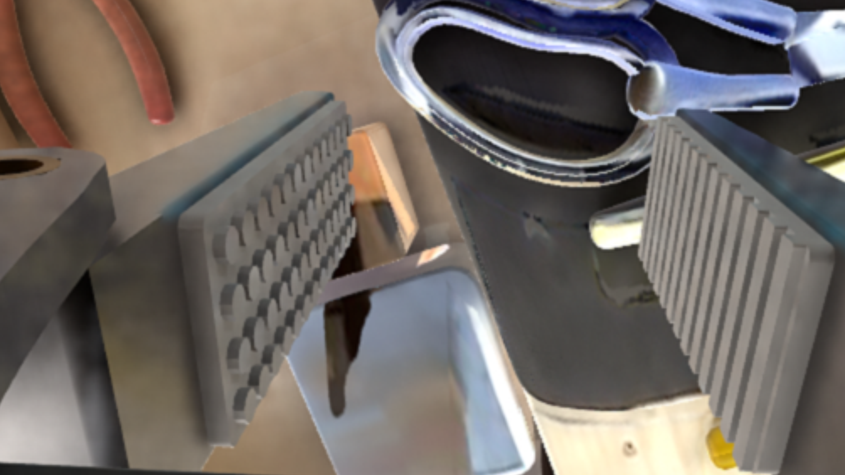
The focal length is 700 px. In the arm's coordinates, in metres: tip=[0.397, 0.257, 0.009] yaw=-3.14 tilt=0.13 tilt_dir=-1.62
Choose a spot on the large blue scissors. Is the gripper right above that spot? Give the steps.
Large blue scissors: pixel (829, 58)
Where the gripper would land: (498, 140)
Error right in the image ≈ 0.075 m
Error up in the image ≈ 0.022 m
Image right, in the arm's axes = (cos(yaw), sin(yaw)) = (cos(-3.14), sin(-3.14)) = (-1.000, -0.002)
Image up, in the arm's axes = (-sin(yaw), cos(yaw)) = (0.002, -1.000)
Move = error right * image right + error up * image up = 0.075 * (-1.000, -0.002) + 0.022 * (0.002, -1.000) = (-0.075, -0.022) m
Target = tip + move = (0.397, 0.257) + (-0.075, -0.022) = (0.322, 0.235) m
Distance to move = sqrt((-0.075)^2 + (-0.022)^2) = 0.078 m
Lined up (within 0.02 m)? 0.078 >= 0.02, so no
